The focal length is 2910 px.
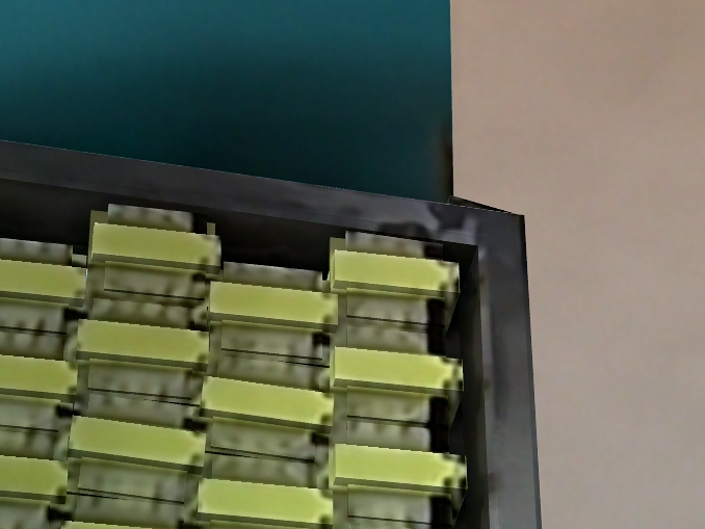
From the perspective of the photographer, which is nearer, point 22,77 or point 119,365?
point 119,365

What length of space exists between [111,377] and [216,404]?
0.57 inches

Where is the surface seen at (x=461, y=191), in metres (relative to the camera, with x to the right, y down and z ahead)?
(0.054, -0.036, 1.449)

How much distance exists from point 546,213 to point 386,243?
1.044m

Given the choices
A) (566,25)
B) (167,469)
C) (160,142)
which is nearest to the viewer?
(167,469)

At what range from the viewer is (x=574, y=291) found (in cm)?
142.1

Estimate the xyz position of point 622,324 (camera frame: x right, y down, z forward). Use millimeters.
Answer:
(131, 29, 1412)

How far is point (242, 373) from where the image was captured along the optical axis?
391 mm

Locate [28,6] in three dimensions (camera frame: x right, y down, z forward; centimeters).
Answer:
(-5.0, -4.0, 45.2)

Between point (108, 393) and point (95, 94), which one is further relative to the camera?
point (95, 94)

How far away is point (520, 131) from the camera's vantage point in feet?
4.864

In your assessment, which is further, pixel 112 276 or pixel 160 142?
pixel 160 142

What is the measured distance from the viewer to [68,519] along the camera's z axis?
0.372m

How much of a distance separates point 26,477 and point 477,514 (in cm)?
6.1

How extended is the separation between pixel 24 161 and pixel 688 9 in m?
1.184

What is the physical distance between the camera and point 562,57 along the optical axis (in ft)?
4.992

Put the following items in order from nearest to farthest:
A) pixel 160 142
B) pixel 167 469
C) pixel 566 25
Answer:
pixel 167 469, pixel 160 142, pixel 566 25

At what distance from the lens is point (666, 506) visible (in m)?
1.347

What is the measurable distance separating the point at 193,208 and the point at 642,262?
1.046 meters

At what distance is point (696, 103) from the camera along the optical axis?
151.8 centimetres

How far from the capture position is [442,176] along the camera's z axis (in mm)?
445

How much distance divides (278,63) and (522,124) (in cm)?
103.8

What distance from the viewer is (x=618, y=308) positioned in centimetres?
141.9
